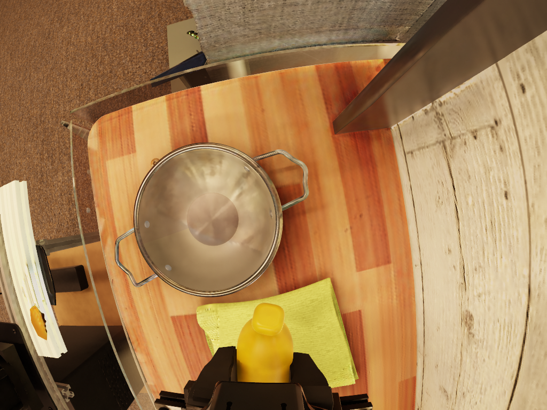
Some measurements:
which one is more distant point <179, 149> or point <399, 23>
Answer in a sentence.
Point <399, 23>, it's more distant.

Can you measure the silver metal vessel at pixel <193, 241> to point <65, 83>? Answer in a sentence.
It comes to 95.9 cm.

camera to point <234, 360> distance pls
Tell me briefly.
Depth: 12.7 cm.

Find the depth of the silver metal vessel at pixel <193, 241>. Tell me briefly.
Looks like 19.6 cm.

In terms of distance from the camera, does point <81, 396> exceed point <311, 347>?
yes

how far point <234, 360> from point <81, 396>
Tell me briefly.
Roughly 44.3 cm in a straight line.

